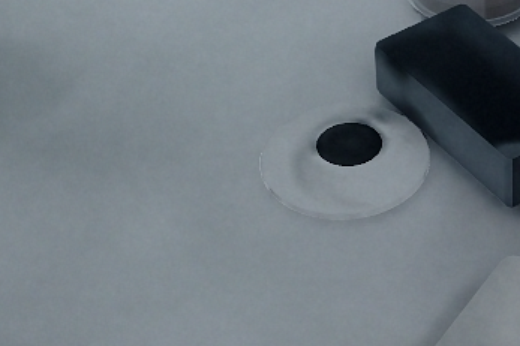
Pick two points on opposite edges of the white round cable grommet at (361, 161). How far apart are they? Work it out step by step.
Physical size ≈ 7.4 cm
Edge pixels: (259, 161), (430, 161)
Size in pixels = 430 − 259 = 171 px
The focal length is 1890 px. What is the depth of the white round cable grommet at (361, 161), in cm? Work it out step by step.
Distance = focal length × physical size / size in pixels = 1890 × 7.4 / 171 = 81.8 cm
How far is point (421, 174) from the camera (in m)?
0.81
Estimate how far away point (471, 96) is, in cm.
80.9
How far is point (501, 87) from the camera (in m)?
0.81
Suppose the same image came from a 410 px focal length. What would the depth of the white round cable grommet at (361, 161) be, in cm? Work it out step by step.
Distance = focal length × physical size / size in pixels = 410 × 7.4 / 171 = 17.7 cm
